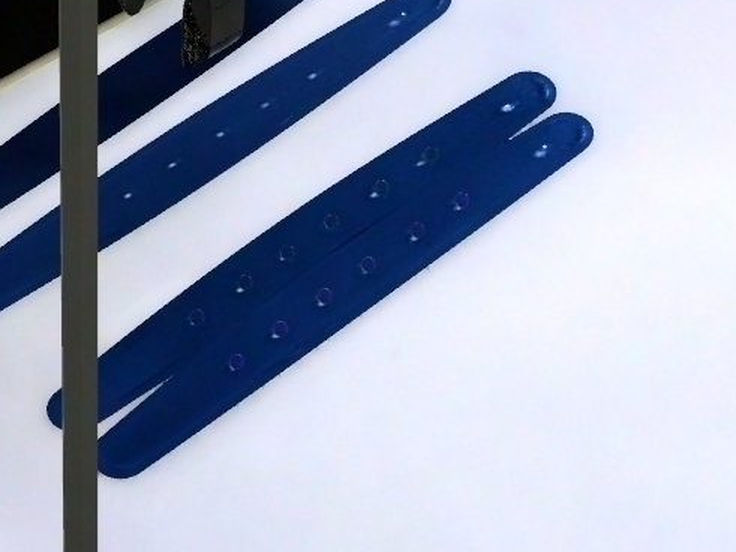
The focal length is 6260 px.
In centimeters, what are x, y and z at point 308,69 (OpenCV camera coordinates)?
(-3.7, -12.7, 385.1)

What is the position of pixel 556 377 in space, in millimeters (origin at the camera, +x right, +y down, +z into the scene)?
(112, 60, 3718)

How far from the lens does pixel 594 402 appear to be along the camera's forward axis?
12.163 ft

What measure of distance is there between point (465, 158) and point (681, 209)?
13.5 centimetres

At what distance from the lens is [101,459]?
3.667 metres

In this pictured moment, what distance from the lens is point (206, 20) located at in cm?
374.4

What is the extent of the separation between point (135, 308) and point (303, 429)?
13.3cm

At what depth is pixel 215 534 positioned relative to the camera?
3640 millimetres

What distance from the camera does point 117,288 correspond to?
12.292 ft

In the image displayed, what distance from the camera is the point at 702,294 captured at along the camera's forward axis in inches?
147.99

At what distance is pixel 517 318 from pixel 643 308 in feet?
0.250

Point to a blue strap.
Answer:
(152, 167)

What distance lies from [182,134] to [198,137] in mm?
10

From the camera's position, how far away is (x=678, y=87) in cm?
385.6

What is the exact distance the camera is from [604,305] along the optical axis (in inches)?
147.70
